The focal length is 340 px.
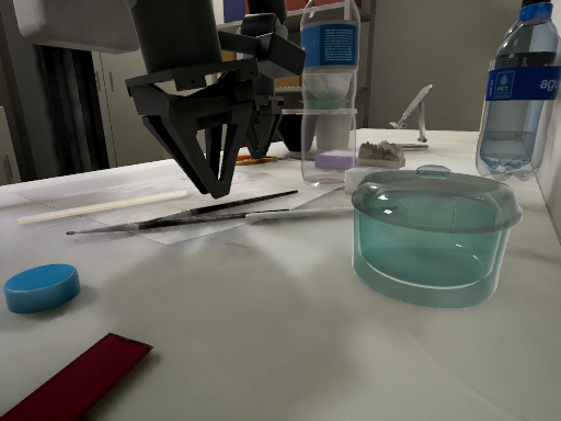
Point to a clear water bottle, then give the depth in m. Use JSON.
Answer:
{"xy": [328, 131], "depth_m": 0.352}

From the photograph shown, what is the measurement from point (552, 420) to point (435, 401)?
0.03 meters

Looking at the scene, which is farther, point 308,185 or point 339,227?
point 308,185

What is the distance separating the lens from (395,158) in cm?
36.2

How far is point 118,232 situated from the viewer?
0.25 meters

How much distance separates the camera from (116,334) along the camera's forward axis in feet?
0.44

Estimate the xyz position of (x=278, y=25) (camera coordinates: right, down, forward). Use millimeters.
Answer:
(-3, -292, 531)

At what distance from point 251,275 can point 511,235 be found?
0.625 feet

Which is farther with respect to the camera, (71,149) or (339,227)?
(71,149)

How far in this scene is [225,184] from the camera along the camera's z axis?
0.28m

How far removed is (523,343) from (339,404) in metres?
0.08

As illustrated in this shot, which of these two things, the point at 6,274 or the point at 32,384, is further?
the point at 6,274

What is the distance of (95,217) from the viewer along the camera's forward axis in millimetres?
286

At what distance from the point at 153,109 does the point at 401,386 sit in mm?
229

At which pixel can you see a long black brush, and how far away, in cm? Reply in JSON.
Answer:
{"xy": [141, 226], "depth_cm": 25.1}

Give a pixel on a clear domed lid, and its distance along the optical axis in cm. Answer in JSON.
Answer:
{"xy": [436, 212], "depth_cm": 13.8}

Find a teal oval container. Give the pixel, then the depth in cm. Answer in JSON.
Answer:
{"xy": [448, 275], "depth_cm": 14.6}

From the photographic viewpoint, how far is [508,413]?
0.10m

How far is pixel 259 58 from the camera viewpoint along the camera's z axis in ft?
0.93

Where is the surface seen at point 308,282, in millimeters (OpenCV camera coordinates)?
(15, 38, 179)

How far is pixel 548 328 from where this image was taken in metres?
0.14

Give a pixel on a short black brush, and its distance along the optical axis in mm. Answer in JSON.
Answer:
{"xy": [174, 215], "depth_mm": 272}
